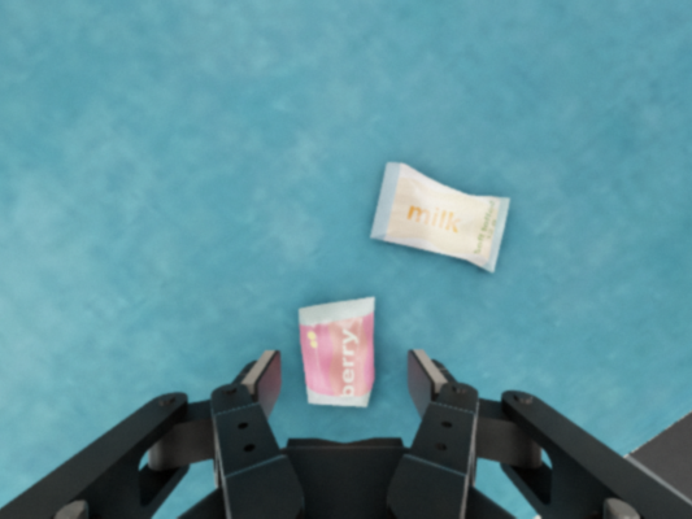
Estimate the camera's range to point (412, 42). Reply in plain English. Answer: Somewhere near 15.9 cm.
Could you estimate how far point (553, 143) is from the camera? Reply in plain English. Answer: Roughly 16.3 cm.
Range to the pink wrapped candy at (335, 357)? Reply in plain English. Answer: 15.4 cm or so.
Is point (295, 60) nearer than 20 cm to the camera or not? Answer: Yep
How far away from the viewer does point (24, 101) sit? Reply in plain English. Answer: Roughly 15.8 cm from the viewpoint.
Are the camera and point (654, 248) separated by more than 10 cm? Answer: Yep
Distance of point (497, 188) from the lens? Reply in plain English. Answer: It's roughly 16.4 cm from the lens.
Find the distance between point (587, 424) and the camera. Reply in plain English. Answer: It's roughly 17.2 cm from the lens.
